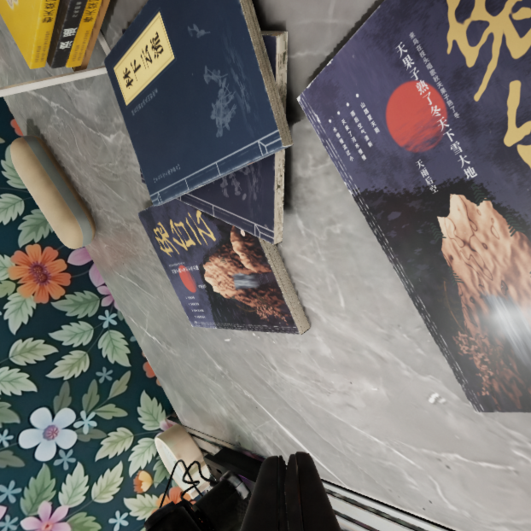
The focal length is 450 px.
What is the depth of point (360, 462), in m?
0.41
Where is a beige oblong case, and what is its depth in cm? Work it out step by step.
Pixel: (27, 157)
Edge pixels: (18, 138), (87, 244)
Size in the image = √((87 − 18)² + (244 − 138)²) = 126 px
True size ≈ 17.7 cm
Depth = focal length × true size / size in the image = 450 × 17.7 / 126 = 63.2 cm
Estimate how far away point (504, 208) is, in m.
0.20
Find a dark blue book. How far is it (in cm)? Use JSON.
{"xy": [213, 43], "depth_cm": 27.4}
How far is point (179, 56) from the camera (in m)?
0.30
